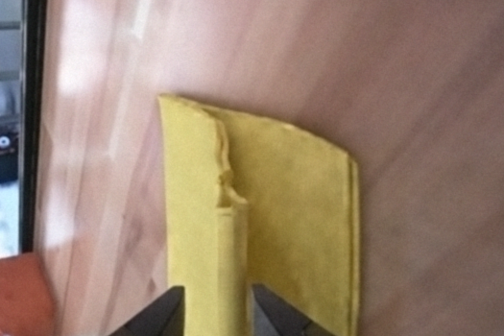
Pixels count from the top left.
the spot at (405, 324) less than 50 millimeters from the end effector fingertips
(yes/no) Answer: No
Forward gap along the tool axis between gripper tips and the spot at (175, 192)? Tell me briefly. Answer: About 119 millimeters.
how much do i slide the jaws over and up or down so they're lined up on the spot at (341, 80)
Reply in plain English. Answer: 47 millimeters to the right and 66 millimeters up in the gripper frame.
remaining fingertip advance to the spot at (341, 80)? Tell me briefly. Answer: Around 38 millimeters forward.
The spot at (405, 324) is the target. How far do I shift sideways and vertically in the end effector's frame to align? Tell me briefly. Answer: Shift 69 millimeters to the right and 20 millimeters down.
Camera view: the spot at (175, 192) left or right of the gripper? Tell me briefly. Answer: Should be left.
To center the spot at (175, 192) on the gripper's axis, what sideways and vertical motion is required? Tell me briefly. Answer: Go 24 millimeters to the left and 13 millimeters down.
